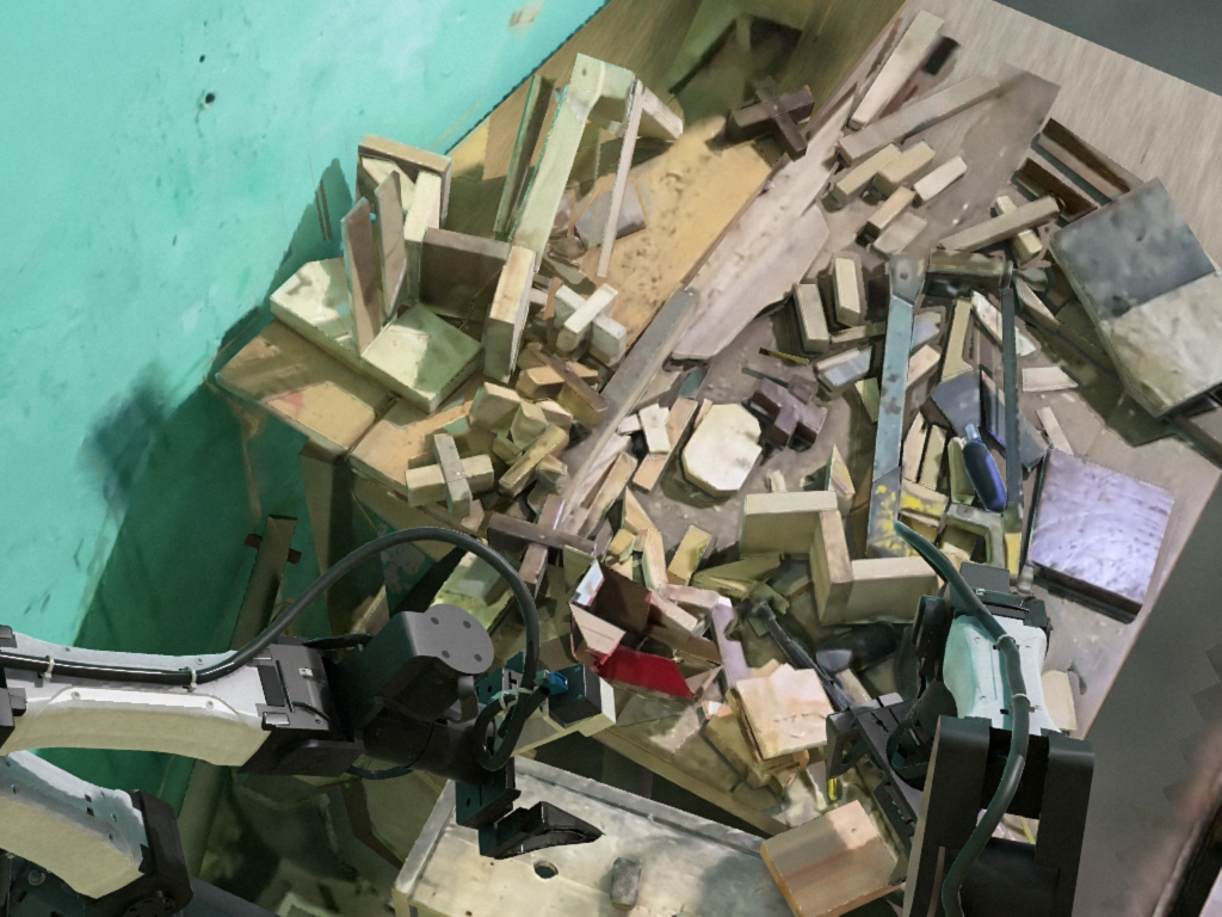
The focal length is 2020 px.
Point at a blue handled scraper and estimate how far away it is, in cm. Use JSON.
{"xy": [966, 388], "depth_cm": 201.2}
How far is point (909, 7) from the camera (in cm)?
234.1
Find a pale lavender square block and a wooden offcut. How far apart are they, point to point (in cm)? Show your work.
Pale lavender square block: pixel (1105, 560), depth ≈ 191.6 cm
Wooden offcut: pixel (846, 279), depth ≈ 206.7 cm
Offset in the image plane ≈ 36.1 cm
Depth offset = 206.7 - 191.6 = 15.1 cm
Distance = √(offset in the image plane² + depth offset²) = √(36.1² + 15.1²) = 39.1 cm
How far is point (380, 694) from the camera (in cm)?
133.2
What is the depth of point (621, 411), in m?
1.942
